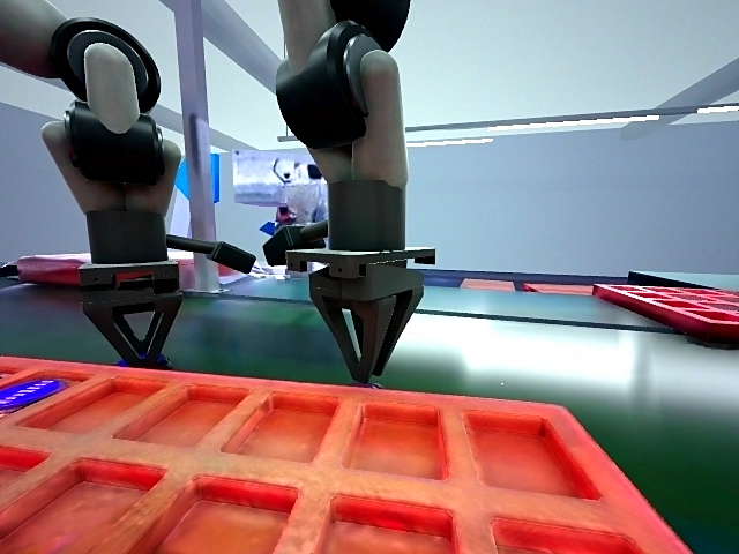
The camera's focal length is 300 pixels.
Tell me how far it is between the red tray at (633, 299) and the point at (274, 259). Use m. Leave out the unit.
0.603
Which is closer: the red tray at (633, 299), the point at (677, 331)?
point at (677, 331)
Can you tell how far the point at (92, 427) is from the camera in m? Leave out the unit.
0.178
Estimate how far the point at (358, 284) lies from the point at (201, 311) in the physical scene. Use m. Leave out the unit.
0.452
